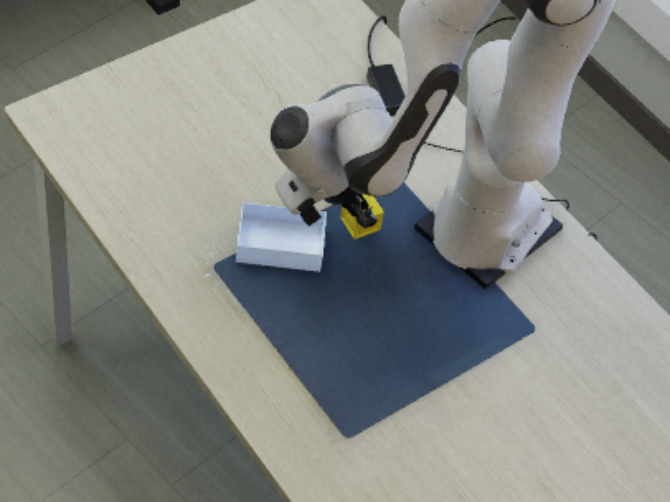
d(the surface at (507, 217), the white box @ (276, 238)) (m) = 0.40
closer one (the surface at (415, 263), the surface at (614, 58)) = surface at (415, 263)
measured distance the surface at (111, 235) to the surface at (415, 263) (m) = 0.53
